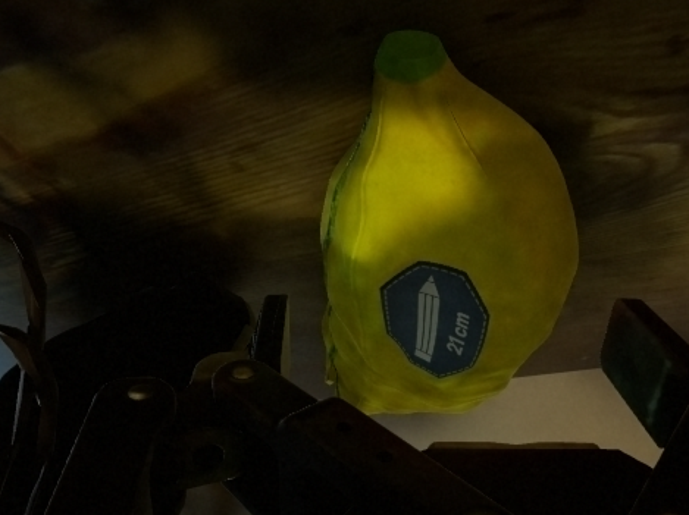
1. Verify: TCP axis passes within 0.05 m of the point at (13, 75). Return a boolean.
False
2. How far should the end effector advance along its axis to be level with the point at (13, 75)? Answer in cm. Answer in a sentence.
To be level with the point at (13, 75), the gripper must still advance 0.8 cm.
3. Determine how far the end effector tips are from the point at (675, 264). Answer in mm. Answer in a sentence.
The gap from the gripper tips to the point at (675, 264) is around 120 mm.
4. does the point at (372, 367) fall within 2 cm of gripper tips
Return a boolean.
False
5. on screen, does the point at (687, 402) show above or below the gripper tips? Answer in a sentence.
In the image, the point at (687, 402) is below the gripper tips.
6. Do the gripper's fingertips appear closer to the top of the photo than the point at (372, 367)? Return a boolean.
True.
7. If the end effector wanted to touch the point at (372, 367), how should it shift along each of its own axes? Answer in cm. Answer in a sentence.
In the end effector's own frame, reaching the point at (372, 367) takes a move of 1.8 cm to the left, 3.7 cm down and 2.9 cm forward.
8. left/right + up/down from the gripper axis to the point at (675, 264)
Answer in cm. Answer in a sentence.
To center the point at (675, 264) on the tool axis, the gripper moves 10.2 cm to the right and 1.2 cm down.
